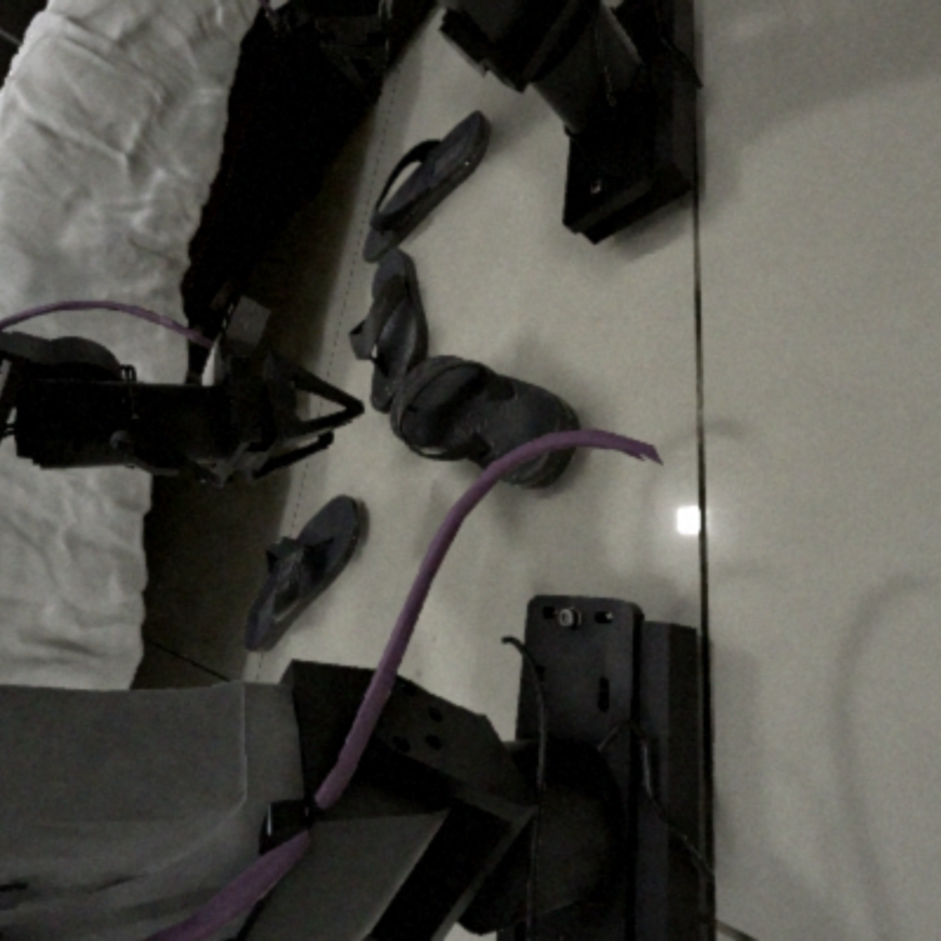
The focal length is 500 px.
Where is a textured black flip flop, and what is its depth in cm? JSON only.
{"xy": [464, 396], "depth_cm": 46.7}
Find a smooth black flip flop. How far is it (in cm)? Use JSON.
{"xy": [452, 154], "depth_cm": 64.5}
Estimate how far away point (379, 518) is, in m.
0.547
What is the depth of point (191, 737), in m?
0.147
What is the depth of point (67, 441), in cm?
29.4
